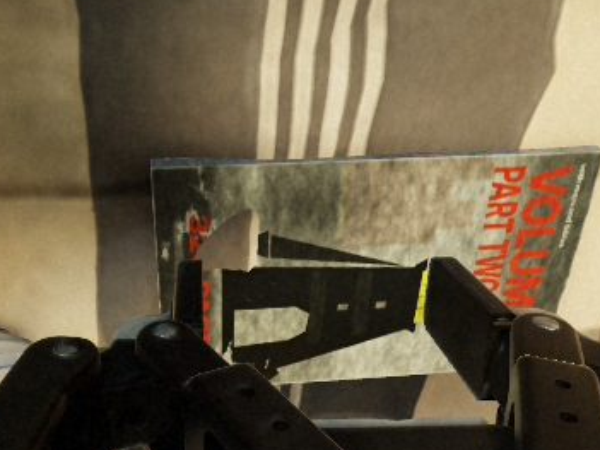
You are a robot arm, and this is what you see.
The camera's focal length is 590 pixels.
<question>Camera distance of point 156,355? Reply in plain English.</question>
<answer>Looking through the camera, point 156,355 is about 11 cm away.</answer>
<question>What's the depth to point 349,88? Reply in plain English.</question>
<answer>From the look of it, point 349,88 is 21 cm from the camera.</answer>
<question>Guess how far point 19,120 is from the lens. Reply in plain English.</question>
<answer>Point 19,120 is at a depth of 19 cm.</answer>
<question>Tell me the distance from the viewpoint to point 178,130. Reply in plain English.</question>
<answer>The distance from the camera to point 178,130 is 21 cm.</answer>
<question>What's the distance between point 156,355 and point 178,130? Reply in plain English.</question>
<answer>The distance from point 156,355 to point 178,130 is 12 cm.</answer>
